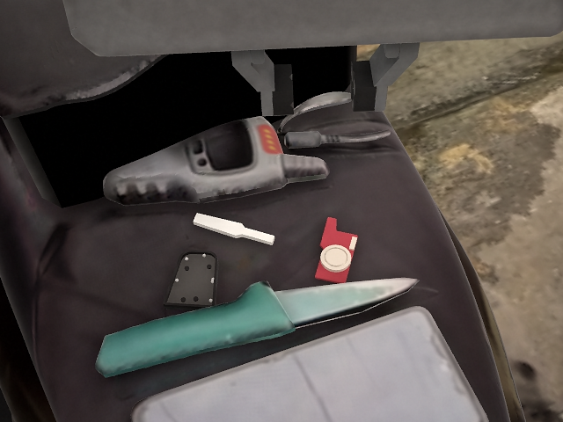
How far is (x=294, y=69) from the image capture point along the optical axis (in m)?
0.471

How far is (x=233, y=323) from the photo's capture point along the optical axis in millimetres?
392

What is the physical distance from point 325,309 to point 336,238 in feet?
0.171

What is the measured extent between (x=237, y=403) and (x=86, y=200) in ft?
0.571

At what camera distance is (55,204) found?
0.463m

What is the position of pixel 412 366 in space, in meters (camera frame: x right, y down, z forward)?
(0.067, 0.080, 0.375)

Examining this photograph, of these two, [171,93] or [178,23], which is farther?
[171,93]

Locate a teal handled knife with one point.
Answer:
(167, 338)

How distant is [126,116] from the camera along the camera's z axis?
16.90 inches

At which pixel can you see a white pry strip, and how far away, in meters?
[207,221], 0.446 meters

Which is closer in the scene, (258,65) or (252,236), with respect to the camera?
(258,65)

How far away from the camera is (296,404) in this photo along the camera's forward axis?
36.6cm

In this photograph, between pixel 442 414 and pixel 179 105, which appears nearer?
pixel 442 414

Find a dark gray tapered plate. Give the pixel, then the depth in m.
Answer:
(189, 268), 0.426 m

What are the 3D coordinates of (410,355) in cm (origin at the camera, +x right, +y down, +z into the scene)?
(6.7, 7.5, 37.8)

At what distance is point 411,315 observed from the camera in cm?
39.2

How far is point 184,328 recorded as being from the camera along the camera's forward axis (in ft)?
1.287

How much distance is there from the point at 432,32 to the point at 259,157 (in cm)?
18.6

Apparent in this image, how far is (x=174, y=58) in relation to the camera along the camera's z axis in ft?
1.369

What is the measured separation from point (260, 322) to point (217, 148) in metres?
0.123
